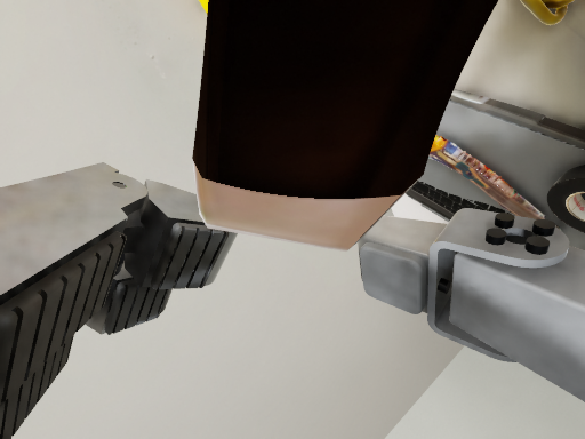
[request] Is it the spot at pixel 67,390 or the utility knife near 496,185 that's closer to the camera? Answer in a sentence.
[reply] The utility knife near 496,185 is closer.
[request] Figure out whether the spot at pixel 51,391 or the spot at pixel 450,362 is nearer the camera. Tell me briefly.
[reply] The spot at pixel 51,391, it seems.
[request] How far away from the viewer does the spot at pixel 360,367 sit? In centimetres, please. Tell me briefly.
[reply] 78.8 cm, roughly.
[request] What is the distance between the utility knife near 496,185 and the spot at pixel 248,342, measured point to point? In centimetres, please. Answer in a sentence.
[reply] They're about 45.6 cm apart.
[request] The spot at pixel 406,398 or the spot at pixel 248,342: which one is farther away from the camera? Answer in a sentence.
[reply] The spot at pixel 406,398, it's more distant.
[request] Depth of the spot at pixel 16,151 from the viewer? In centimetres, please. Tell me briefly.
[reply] Around 30.1 cm.
